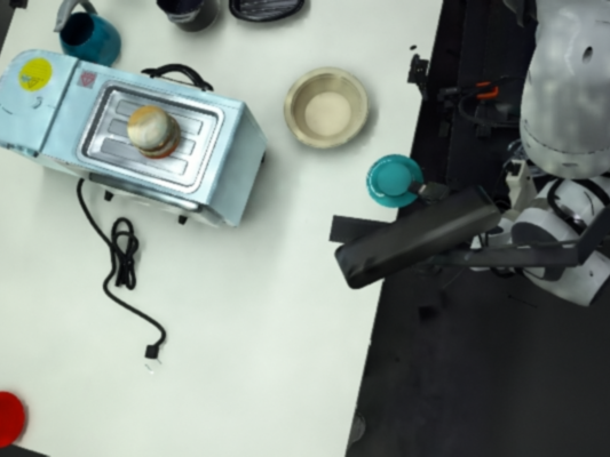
Question: I'd like the distance from the camera to the red plate at 6,408. [cm] No need to be exact. Number only.
Answer: 114

Question: I'd like the distance from the camera to the beige bowl at 311,107. [cm] No need to be exact. Number only.
Answer: 117

Question: I'd like the distance from the camera to the teal plate at 398,168. [cm] No need to be exact. Number only.
Answer: 111

Question: I'd like the distance from the camera to the toy hamburger at 150,133. [cm] No need to be exact. Number only.
Answer: 93

Question: I'd like the distance from the camera to the light blue oven at 53,123. [cm] No need to be exact. Number only.
Answer: 103

Question: I'd like the distance from the camera to pixel 166,194. [cm] No need to be exact. Number only.
Answer: 99

Question: does pixel 256,136 exceed 50cm in distance from the camera
Answer: Yes.

